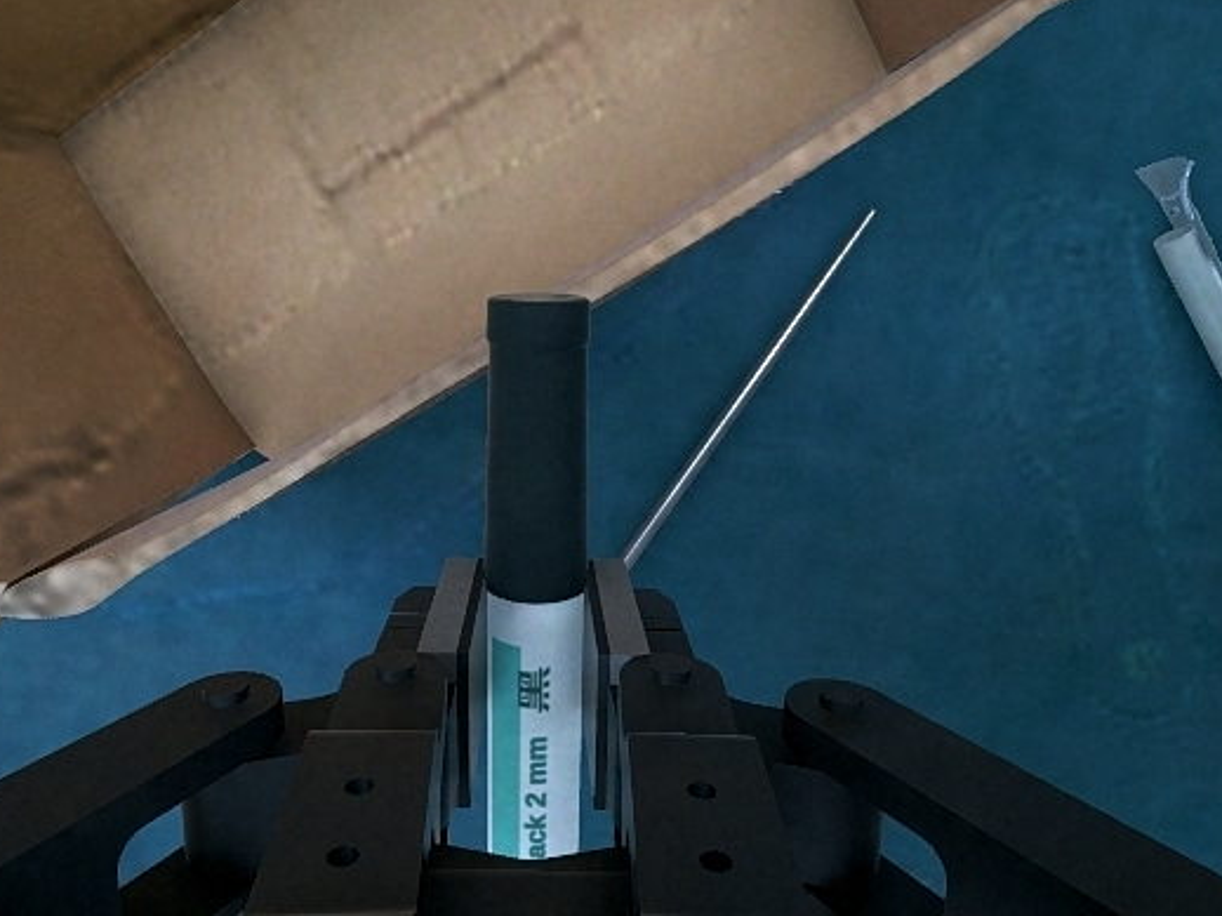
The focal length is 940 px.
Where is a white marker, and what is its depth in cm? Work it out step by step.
Location: (516, 719)
Edges: (487, 725), (581, 725)
Apparent size = 581 - 487 = 94 px
Real size ≈ 1.5 cm
Depth = focal length × real size / apparent size = 940 × 1.5 / 94 = 15.0 cm
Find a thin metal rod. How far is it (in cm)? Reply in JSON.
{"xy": [749, 387], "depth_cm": 29.2}
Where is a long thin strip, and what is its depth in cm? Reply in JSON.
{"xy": [1190, 248], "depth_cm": 26.9}
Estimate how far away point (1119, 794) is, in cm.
32.0
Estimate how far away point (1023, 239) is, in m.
0.282
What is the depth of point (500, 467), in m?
0.138
